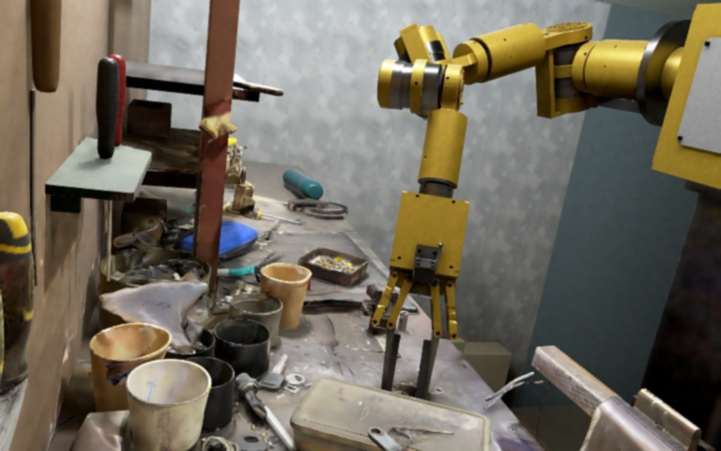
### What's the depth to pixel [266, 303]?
32.4 inches

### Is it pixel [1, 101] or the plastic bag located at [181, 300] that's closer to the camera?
Pixel [1, 101]

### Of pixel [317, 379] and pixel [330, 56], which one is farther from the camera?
Pixel [330, 56]

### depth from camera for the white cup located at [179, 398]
23.0 inches

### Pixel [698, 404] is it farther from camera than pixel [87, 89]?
Yes

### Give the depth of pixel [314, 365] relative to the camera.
29.8 inches

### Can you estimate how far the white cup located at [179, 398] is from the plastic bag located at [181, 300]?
4.1 inches

